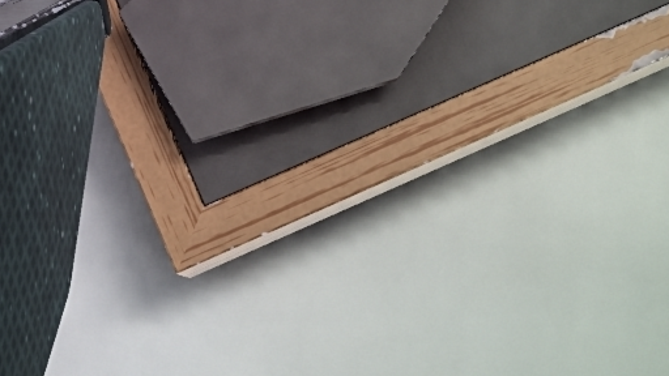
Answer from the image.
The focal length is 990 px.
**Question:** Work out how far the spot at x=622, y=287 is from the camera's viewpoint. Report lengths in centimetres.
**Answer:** 20.5 cm

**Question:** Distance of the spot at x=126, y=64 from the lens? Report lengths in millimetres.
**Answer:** 184 mm

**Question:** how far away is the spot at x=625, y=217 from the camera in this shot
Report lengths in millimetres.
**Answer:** 207 mm

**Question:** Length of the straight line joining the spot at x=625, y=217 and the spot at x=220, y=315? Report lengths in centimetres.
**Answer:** 8.7 cm

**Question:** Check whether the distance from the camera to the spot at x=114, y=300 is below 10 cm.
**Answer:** no

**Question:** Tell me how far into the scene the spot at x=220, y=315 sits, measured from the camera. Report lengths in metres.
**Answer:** 0.203 m

